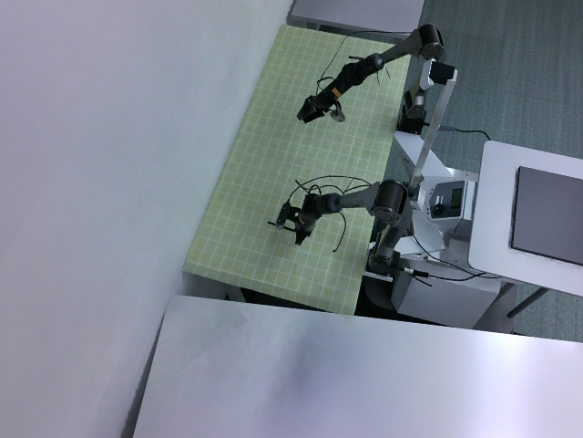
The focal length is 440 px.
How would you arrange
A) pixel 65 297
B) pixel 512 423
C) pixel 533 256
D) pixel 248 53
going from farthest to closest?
pixel 248 53 > pixel 533 256 > pixel 512 423 > pixel 65 297

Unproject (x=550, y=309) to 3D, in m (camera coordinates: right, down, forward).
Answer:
(1.255, 0.439, 2.153)

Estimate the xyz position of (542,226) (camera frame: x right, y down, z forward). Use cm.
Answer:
(81.7, 2.5, 144.9)

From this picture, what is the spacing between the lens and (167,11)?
1.060 metres

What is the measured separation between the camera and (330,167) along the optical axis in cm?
167.9

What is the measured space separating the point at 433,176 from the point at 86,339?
130.9 centimetres

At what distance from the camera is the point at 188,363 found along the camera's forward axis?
4.515 feet

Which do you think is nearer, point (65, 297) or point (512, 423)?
point (65, 297)

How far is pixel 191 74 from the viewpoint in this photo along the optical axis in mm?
1263

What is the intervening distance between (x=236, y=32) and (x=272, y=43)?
0.491 metres

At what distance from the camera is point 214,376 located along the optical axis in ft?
4.449

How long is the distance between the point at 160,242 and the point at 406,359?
32.32 inches

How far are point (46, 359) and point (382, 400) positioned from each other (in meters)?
0.900

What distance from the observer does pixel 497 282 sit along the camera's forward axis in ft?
5.424

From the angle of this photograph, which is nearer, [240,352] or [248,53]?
[240,352]

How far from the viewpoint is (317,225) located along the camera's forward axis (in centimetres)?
157.1

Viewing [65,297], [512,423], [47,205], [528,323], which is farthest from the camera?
[528,323]

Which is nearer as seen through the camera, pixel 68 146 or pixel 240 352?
pixel 68 146

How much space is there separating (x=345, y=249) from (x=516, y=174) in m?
0.660

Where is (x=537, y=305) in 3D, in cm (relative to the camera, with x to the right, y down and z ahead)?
(120.0, 41.9, 216.5)

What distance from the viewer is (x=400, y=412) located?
1.291 metres

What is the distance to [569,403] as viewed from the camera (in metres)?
1.285

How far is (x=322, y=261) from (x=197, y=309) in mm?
445
